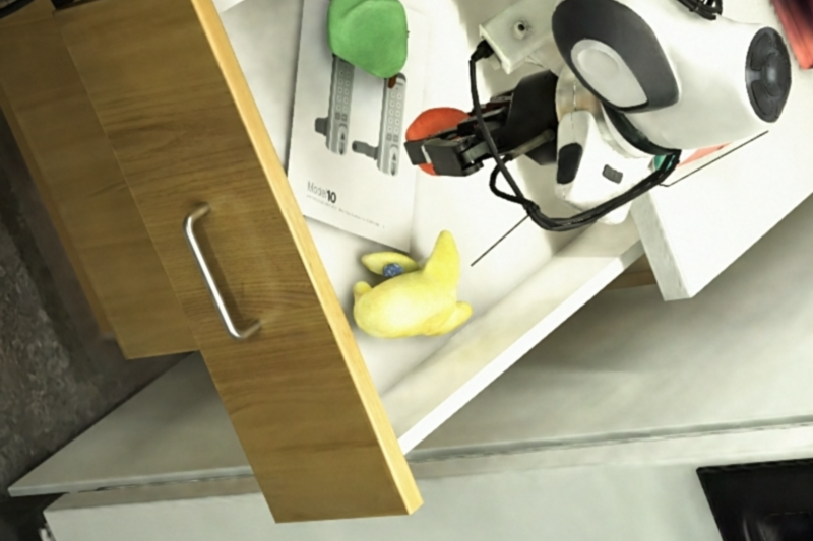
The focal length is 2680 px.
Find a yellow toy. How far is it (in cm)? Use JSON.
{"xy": [418, 307], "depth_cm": 220.6}
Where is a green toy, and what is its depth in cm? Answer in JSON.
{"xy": [360, 13], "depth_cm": 219.7}
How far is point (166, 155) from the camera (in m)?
2.05
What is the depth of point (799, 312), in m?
2.41
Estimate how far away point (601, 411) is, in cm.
236.6
